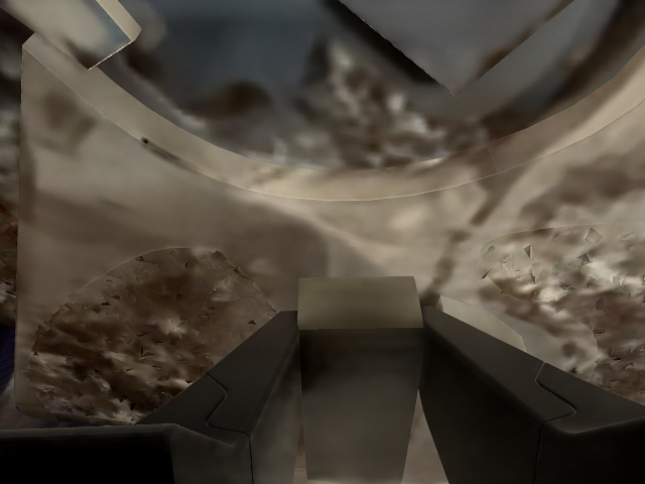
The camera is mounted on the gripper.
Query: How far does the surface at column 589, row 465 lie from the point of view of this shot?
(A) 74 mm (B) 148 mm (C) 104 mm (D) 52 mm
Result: D
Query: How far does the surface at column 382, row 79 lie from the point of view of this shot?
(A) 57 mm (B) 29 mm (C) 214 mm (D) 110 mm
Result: D
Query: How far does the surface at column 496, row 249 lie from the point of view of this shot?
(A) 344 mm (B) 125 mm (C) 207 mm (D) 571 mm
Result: B
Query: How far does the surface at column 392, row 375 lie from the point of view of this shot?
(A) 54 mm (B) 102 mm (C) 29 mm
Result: B
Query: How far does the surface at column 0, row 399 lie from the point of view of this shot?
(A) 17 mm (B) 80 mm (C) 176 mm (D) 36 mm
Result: C
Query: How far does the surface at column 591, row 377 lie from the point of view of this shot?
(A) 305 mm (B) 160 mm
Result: B
